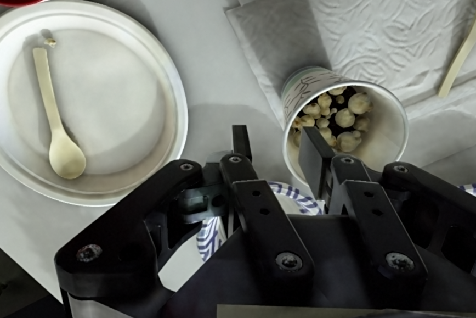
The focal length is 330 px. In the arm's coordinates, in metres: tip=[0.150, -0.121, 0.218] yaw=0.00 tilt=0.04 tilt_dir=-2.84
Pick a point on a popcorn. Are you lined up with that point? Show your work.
Popcorn: at (357, 102)
Where the gripper would land: (253, 70)
Offset right in the image ≈ 0.079 m
Offset up in the image ≈ -0.005 m
Image right, in the arm's axes = (cos(yaw), sin(yaw)) = (cos(0.00), sin(0.00)) = (1.000, 0.000)
Image up, in the arm's axes = (-sin(yaw), cos(yaw)) = (0.000, 1.000)
Move = offset right · image right + offset up · image up = 0.079 · (1.000, 0.000) + (-0.005) · (0.000, 1.000) = (0.079, -0.005) m
New position = tip + move = (0.150, -0.121) + (0.079, -0.005) = (0.229, -0.126) m
Distance to move = √(0.079² + (-0.005)²) = 0.079 m
Lined up (within 0.02 m)? 0.079 ≥ 0.02, so no
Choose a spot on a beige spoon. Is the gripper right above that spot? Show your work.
Beige spoon: at (74, 162)
Where the gripper would land: (253, 70)
Offset right in the image ≈ -0.195 m
Offset up in the image ≈ -0.112 m
Image right, in the arm's axes = (cos(yaw), sin(yaw)) = (cos(0.00), sin(0.00)) = (1.000, 0.000)
Image up, in the arm's axes = (-sin(yaw), cos(yaw)) = (0.000, 1.000)
Move = offset right · image right + offset up · image up = -0.195 · (1.000, 0.000) + (-0.112) · (0.000, 1.000) = (-0.195, -0.112) m
New position = tip + move = (0.150, -0.121) + (-0.195, -0.112) = (-0.045, -0.233) m
Distance to move = √((-0.195)² + (-0.112)²) = 0.225 m
Lined up (within 0.02 m)? 0.225 ≥ 0.02, so no
